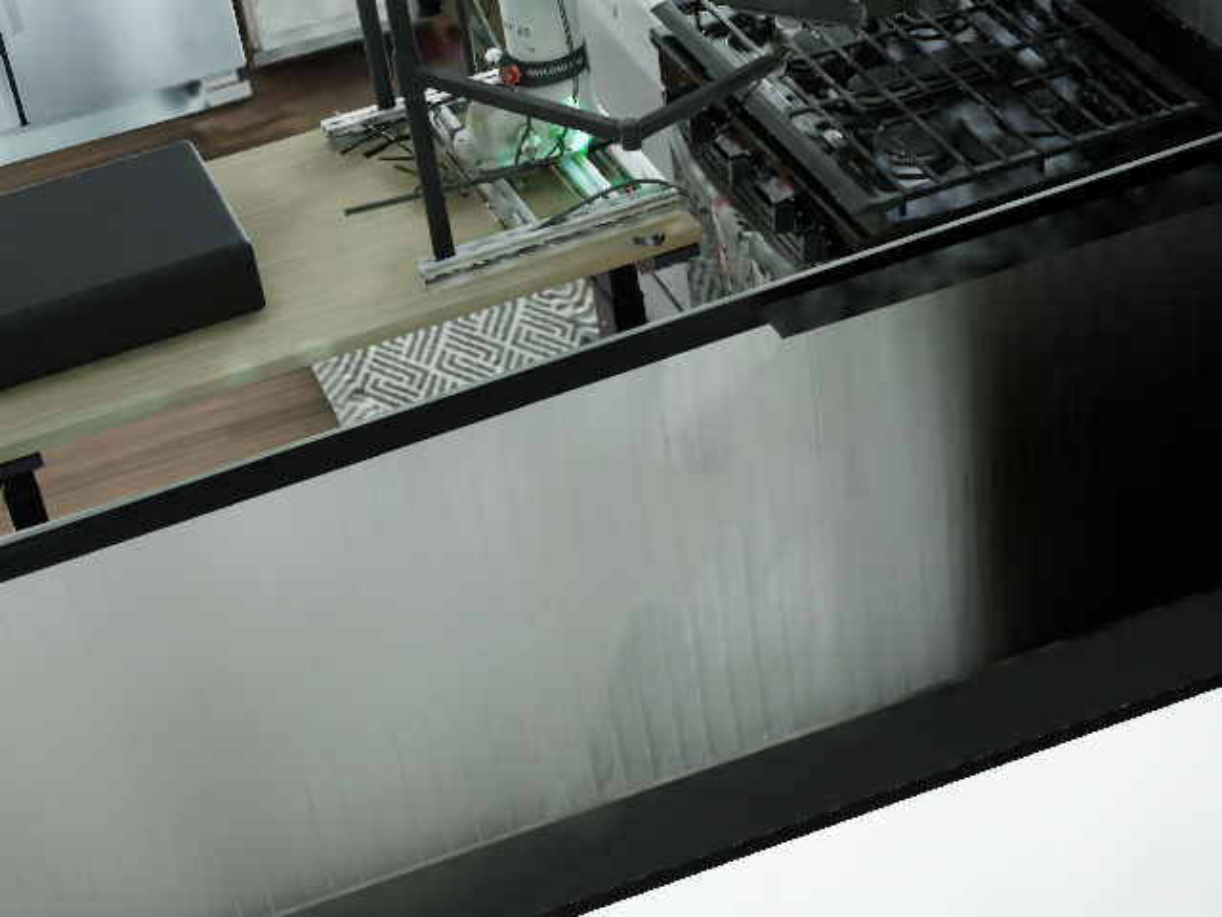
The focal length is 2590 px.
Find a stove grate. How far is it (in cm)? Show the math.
Position in the image: (1089, 20)
Edge pixels: (798, 159), (1151, 55)
Span in pixels = √((1151 − 798)² + (159 − 55)²) = 368 px
Actual span ≈ 54.5 cm
Distance = focal length × actual span / span in pixels = 2590 × 54.5 / 368 = 383.6 cm
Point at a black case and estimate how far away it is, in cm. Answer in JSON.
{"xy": [84, 285], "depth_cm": 348.1}
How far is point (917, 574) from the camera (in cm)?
368.9
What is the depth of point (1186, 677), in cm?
397.8
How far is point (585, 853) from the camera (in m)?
3.73
